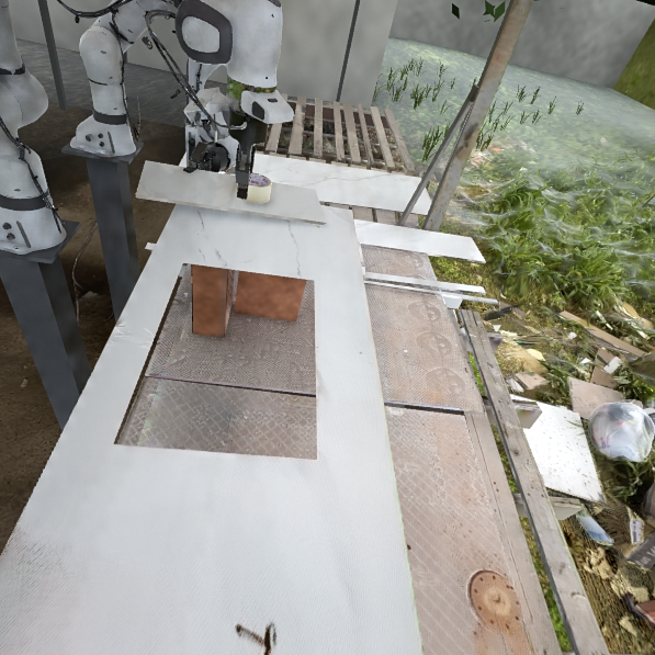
Can you tell if pixel <304, 349> is more than 3 metres away from the camera? Answer yes or no. -> No
Tell me whether pixel <282, 470> is closer to the camera than the white slab located at <120, 557>. Answer yes or no. -> No
I need to know: is pixel <275, 470> nearer the camera than the red brick located at <205, 306> is? Answer yes or no. -> Yes
The light grey rectangular tile located at <160, 187> is how far from the camera? -> 1.083 metres
Guess how far pixel <194, 292> is from the lens. -> 1.074 metres
